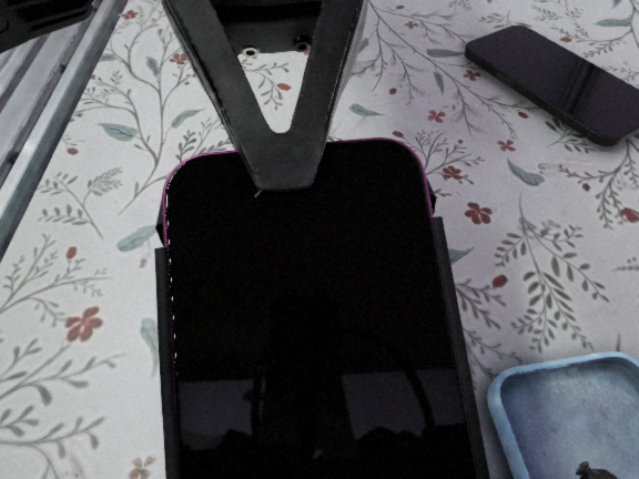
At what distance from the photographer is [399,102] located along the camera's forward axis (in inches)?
12.96

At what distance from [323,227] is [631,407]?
0.178m

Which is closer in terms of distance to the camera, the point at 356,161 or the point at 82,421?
the point at 356,161

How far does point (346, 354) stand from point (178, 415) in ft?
0.139

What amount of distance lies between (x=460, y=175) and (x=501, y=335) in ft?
0.367

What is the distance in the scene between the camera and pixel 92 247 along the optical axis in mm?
258

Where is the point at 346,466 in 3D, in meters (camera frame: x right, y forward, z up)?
(0.007, 0.104, -0.054)

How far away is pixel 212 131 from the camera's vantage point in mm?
315

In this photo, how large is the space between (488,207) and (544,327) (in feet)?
0.266

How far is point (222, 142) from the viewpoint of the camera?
308mm

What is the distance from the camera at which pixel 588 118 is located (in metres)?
0.296

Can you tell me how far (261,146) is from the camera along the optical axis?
0.375 ft

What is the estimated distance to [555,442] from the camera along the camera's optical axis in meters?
0.184

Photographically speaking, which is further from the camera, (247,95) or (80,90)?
(80,90)

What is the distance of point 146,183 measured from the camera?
0.287 metres

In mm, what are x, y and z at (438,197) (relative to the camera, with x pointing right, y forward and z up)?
(76, 273, 26)
